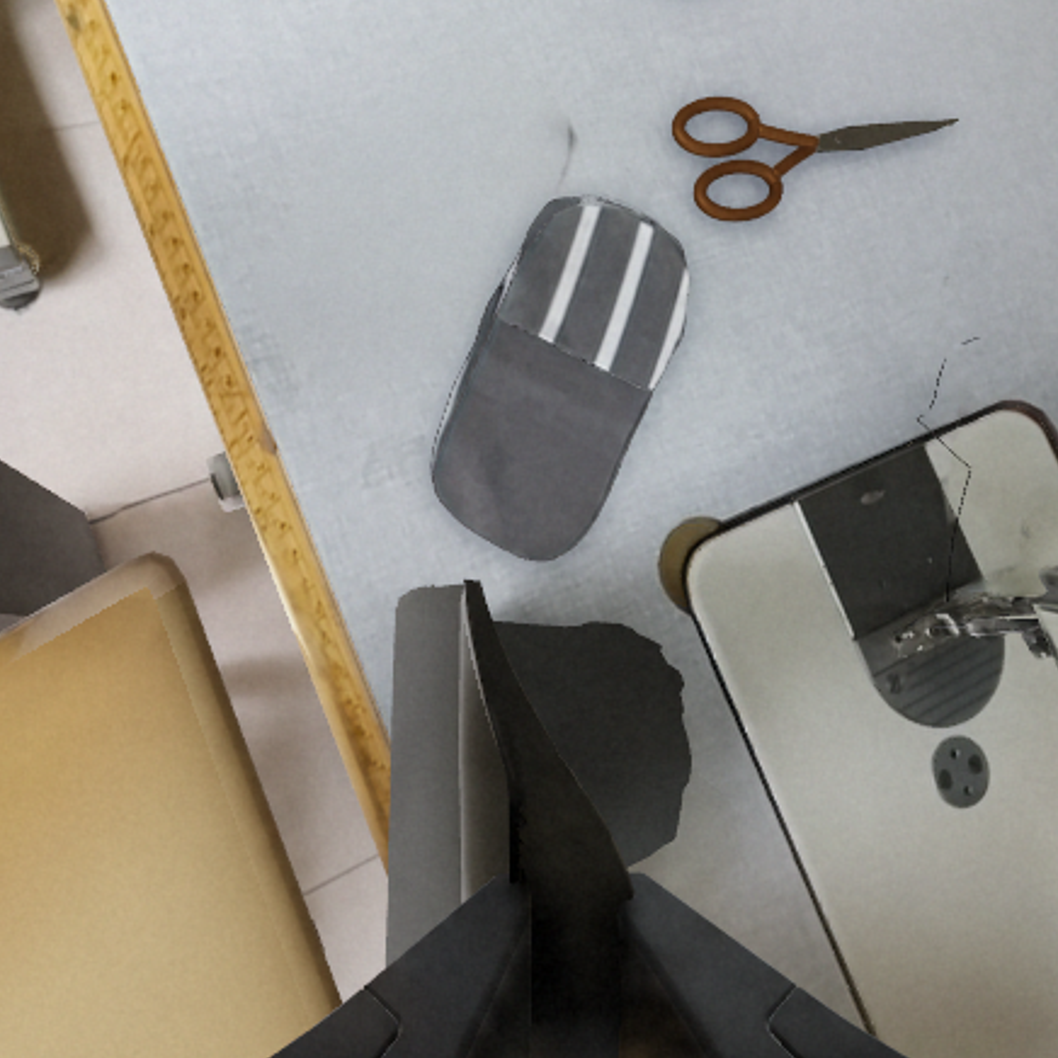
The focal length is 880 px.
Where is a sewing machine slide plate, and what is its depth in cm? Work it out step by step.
Location: (877, 569)
Edge pixels: (856, 467), (917, 604)
Apparent span = √((917 - 856)² + (604 - 467)²) = 150 px
Physical span ≈ 5.9 cm
Depth = focal length × physical span / apparent span = 880 × 5.9 / 150 = 34.6 cm
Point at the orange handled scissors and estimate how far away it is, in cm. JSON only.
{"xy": [874, 137], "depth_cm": 38.2}
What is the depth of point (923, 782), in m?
0.332
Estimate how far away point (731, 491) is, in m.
0.336
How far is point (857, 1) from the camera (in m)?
0.405
